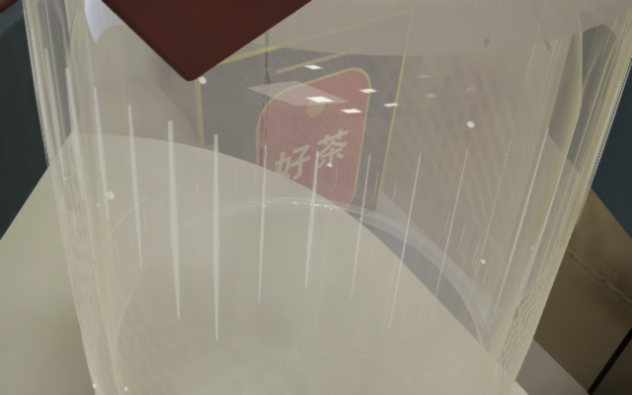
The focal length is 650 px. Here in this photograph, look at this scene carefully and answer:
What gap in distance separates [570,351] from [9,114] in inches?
30.23

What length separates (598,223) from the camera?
0.644 meters

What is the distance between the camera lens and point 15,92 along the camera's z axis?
0.239 feet

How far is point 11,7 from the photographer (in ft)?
0.255

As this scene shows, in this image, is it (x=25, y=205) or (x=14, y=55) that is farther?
(x=25, y=205)

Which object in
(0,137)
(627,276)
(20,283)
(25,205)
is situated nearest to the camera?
(0,137)

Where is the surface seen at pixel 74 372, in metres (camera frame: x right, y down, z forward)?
(-0.103, 0.074, 0.276)

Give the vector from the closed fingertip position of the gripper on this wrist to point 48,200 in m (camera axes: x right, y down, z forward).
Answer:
(-0.144, 0.026, 0.245)

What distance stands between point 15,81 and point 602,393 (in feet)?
2.538

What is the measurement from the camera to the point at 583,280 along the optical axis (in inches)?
27.10

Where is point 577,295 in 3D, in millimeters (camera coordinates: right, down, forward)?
(283, 106, 703)

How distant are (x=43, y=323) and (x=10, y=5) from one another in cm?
24.4

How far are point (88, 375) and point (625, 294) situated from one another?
0.550 meters

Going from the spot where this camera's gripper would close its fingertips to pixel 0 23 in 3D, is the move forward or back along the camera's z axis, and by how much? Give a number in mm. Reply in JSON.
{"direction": "back", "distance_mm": 31}

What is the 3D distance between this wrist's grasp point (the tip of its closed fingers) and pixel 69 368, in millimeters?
225

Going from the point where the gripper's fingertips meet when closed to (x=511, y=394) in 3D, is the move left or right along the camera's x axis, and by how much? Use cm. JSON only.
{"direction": "right", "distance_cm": 8.4}

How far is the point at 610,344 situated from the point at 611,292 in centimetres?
6.4

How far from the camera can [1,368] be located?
10.81 inches

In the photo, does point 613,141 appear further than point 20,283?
No

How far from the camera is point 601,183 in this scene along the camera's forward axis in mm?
84

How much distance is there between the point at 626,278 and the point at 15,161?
2.183ft

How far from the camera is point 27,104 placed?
0.250 feet

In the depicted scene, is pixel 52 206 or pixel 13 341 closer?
pixel 13 341

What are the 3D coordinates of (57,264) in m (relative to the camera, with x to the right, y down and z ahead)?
(-0.126, 0.033, 0.317)

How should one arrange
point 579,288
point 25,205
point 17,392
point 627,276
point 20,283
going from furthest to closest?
point 579,288
point 627,276
point 25,205
point 20,283
point 17,392

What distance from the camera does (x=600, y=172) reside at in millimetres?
85

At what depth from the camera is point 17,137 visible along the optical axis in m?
0.074
